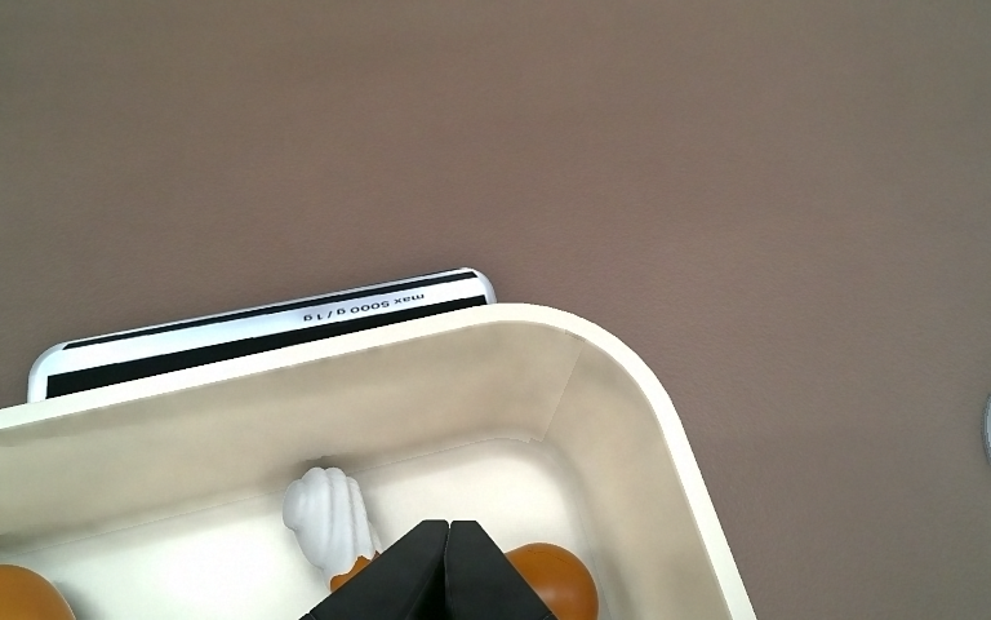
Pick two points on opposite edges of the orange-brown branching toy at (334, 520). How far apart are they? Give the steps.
Physical size ≈ 1.8 cm
Edge pixels: (299, 546), (363, 501)
Size in pixels = √((363 − 299)² + (546 − 501)²) = 78 px
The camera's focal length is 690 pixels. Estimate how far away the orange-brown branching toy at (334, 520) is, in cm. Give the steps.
Distance from the camera = focal length × physical size ÷ size in pixels = 690 × 1.8 ÷ 78 = 15.9 cm
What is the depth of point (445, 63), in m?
0.305
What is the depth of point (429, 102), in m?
0.295
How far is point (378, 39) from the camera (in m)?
0.309
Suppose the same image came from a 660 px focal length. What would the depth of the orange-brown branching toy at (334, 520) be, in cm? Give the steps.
Distance from the camera = focal length × physical size ÷ size in pixels = 660 × 1.8 ÷ 78 = 15.2 cm
